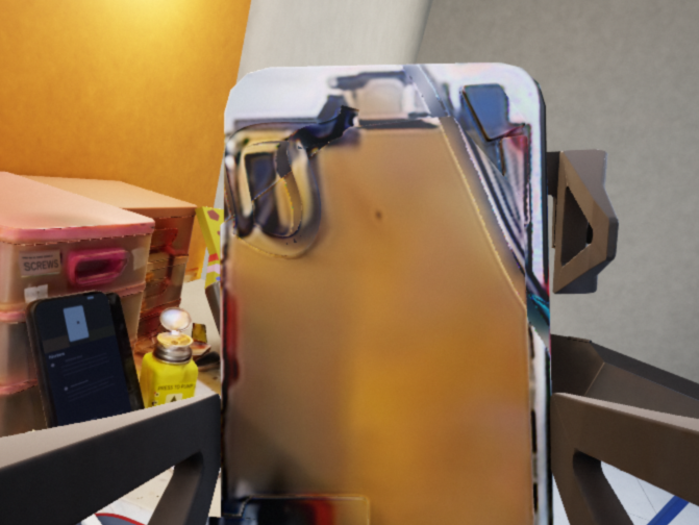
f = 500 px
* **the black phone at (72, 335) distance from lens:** 441 millimeters
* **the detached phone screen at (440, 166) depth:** 114 millimeters
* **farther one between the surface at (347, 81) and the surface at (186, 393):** the surface at (186, 393)
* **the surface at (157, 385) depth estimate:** 527 millimeters
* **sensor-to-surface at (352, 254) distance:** 112 millimeters
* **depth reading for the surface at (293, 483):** 105 millimeters
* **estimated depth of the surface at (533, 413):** 107 millimeters
